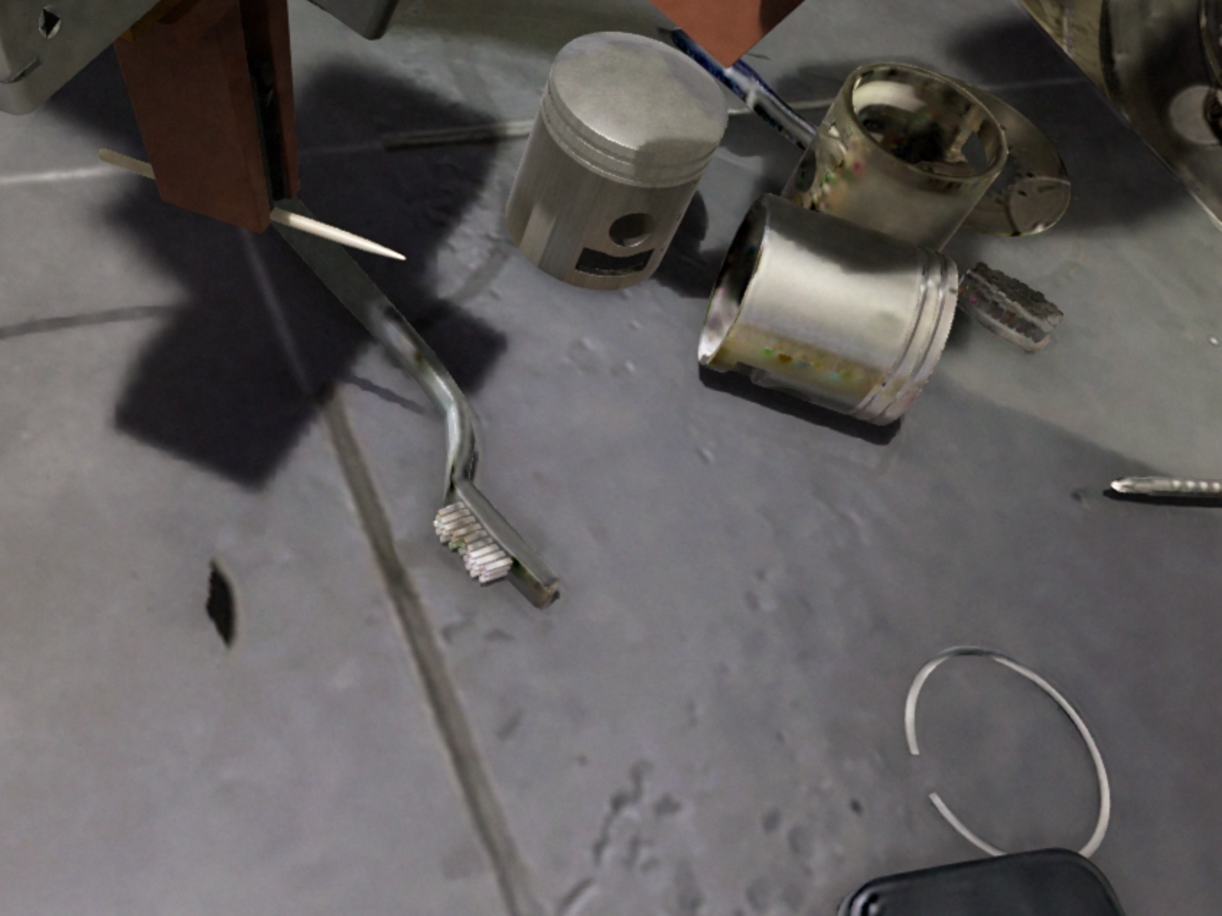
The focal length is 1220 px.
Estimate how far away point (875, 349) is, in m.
0.358
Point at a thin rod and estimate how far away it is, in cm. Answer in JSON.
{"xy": [308, 222], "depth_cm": 27.7}
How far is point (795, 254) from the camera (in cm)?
35.6
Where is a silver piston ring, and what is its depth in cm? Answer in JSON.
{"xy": [1101, 831], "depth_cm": 33.0}
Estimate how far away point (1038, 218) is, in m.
0.484
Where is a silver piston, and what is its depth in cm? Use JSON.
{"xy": [854, 312], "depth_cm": 35.6}
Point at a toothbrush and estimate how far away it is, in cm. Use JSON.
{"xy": [987, 293], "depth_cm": 43.0}
